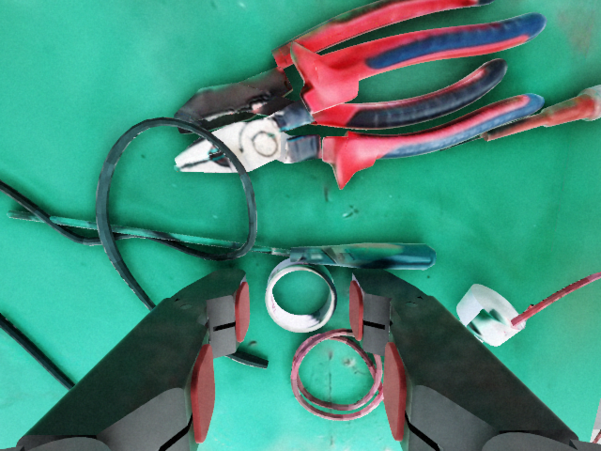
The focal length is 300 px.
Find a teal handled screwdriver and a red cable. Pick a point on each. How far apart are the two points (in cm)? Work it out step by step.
Teal handled screwdriver: at (386, 254), depth: about 20.4 cm
Red cable: at (346, 407), depth: about 24.5 cm
Offset in the image plane: about 12.8 cm
Depth offset = 24.5 - 20.4 = 4.1 cm
Straight-line distance = sqrt(offset in the image plane^2 + depth offset^2) = sqrt(12.8^2 + 4.1^2) = 13.4 cm
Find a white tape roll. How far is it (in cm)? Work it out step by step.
Pixel: (291, 319)
Opposite edges: (265, 290), (336, 303)
Span in pixels = sqrt((336 - 265)^2 + (303 - 290)^2) = 72 px
Actual span: about 5.0 cm
Distance from the camera = focal length * actual span / span in pixels = 300 * 5.0 / 72 = 20.8 cm
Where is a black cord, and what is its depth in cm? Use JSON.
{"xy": [102, 209], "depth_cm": 20.2}
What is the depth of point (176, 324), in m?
0.143
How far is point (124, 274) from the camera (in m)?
0.214
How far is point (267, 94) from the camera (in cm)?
19.2
